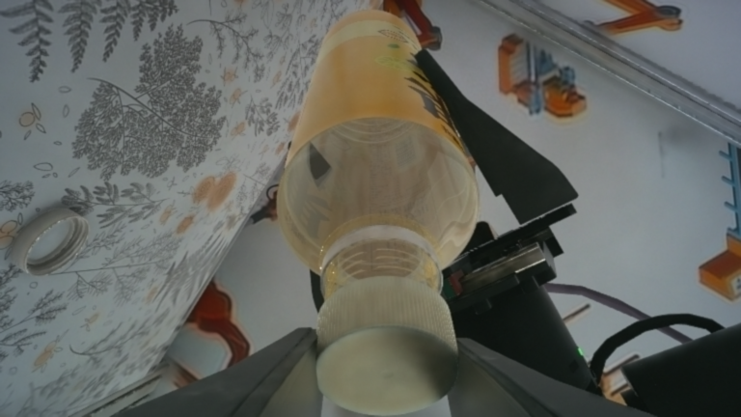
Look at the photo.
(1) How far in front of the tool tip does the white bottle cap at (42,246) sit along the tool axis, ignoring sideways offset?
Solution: Around 0.129 m
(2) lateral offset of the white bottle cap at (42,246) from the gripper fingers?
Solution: Left by 0.194 m
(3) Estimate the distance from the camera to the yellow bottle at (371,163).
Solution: Around 0.112 m
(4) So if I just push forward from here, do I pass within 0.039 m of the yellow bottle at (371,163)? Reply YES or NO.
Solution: YES
